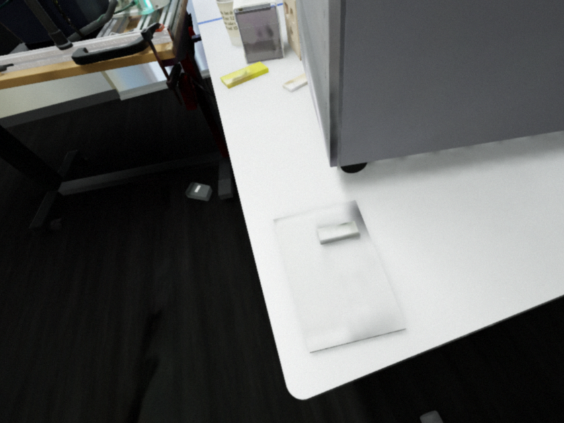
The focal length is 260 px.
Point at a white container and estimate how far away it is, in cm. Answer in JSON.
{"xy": [264, 37], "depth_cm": 71.8}
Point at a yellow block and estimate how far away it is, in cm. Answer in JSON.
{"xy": [237, 80], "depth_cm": 70.3}
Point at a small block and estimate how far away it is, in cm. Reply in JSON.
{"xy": [344, 229], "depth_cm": 38.6}
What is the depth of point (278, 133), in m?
0.572
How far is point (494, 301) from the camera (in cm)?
33.0
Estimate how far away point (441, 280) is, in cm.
35.2
